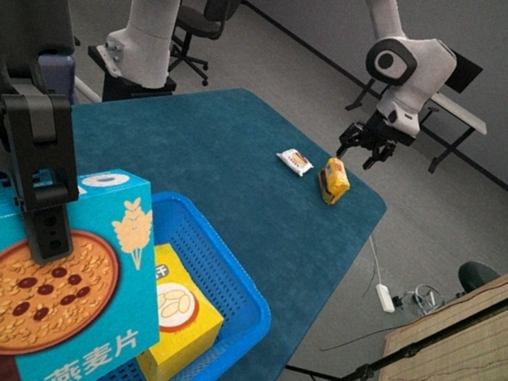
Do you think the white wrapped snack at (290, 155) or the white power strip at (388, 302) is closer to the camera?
The white wrapped snack is nearer.
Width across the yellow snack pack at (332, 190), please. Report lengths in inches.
3.1 inches
